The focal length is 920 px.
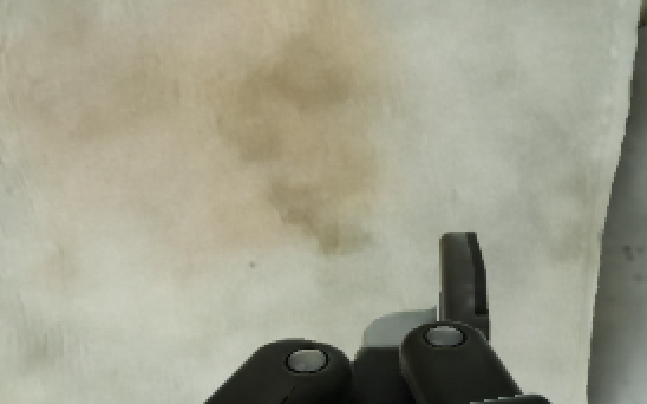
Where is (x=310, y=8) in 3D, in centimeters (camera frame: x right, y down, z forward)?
(-0.2, -3.9, 19.0)

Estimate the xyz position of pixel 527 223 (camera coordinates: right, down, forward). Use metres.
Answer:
(0.046, 0.005, 0.207)

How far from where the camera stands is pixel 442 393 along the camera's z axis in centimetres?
10.9

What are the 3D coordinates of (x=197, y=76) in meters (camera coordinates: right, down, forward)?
(-0.026, -0.026, 0.200)

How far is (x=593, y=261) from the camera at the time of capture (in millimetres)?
187

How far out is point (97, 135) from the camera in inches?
8.02

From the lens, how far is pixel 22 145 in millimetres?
205

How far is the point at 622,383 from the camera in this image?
0.225m

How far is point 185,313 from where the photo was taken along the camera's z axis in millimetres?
226

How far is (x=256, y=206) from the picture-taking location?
0.701ft

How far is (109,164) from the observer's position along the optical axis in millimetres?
207

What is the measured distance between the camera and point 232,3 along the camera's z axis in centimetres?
19.2
